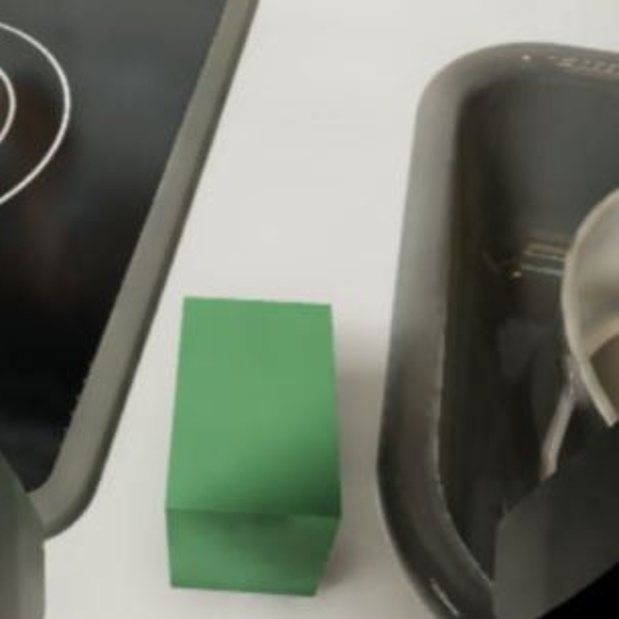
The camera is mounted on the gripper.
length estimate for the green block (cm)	5.1
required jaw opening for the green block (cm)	2.6
